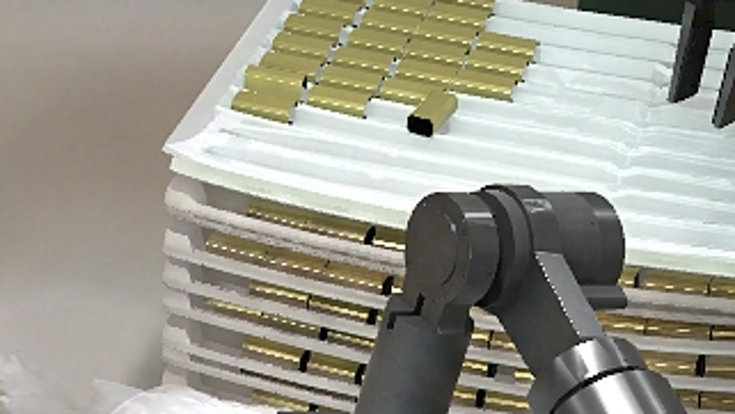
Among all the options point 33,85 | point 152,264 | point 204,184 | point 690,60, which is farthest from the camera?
point 33,85

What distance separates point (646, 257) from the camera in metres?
1.90

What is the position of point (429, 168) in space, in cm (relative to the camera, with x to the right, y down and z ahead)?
(3.9, -2.4, 194.6)

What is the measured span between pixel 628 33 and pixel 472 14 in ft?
0.35

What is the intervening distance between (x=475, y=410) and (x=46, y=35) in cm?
75.0

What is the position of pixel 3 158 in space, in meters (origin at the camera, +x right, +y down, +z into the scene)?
(-0.283, -0.037, 2.400)

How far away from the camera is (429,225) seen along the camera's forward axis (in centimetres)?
155.9

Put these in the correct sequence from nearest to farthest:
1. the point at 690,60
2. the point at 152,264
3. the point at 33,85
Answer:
the point at 690,60, the point at 152,264, the point at 33,85

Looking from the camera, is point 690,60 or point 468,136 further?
point 468,136

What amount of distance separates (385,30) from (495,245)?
566mm

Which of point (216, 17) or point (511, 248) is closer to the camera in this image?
point (511, 248)

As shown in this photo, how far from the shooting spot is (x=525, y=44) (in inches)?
81.58

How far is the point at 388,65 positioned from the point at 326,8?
84 mm

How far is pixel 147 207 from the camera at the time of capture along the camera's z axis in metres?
2.35

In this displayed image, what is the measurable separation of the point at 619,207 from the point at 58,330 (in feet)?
1.57

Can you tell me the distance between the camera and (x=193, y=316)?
1989mm

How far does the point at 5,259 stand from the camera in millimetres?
2276

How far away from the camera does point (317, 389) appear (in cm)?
200.1

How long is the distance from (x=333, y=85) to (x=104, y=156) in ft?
1.42

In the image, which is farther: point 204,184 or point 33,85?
point 33,85

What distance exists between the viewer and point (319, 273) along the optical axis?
6.419 feet

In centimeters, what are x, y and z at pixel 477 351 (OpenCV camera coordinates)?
(6.9, 9.0, 193.9)

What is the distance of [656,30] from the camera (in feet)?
6.93
